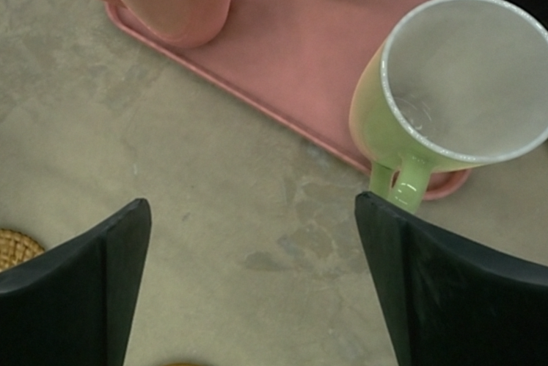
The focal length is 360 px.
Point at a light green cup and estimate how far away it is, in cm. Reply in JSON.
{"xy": [466, 79], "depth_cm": 21.9}
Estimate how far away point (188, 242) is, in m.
0.261
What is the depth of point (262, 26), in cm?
28.6
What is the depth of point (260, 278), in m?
0.253
